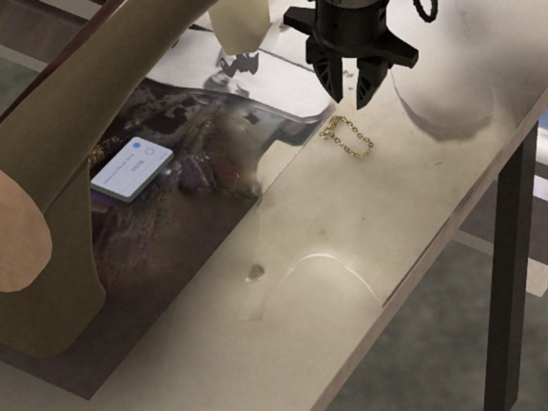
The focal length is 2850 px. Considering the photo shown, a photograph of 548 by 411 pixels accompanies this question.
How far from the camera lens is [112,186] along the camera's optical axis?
9.867ft

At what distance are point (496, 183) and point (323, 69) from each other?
0.626 meters

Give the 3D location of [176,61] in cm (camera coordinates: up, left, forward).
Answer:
(15.9, 10.8, 314.9)

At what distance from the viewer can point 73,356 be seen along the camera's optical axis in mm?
2855

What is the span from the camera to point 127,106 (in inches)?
122.30

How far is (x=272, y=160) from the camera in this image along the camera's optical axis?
9.991ft

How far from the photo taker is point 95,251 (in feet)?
9.695

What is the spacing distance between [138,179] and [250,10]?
214 mm

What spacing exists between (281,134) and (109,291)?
0.941 ft

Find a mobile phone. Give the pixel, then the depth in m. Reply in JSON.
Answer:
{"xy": [141, 163], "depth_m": 3.032}

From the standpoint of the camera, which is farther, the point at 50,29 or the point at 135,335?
the point at 50,29

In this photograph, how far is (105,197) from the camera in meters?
3.010

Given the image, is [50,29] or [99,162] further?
[50,29]

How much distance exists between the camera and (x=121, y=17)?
284.3 centimetres

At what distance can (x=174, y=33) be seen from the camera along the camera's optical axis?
2.868 meters

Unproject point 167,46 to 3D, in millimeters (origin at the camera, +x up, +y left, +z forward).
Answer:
(160, 107, 2865)

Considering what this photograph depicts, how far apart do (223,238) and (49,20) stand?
3.067 ft

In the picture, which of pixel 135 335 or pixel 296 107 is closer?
pixel 135 335
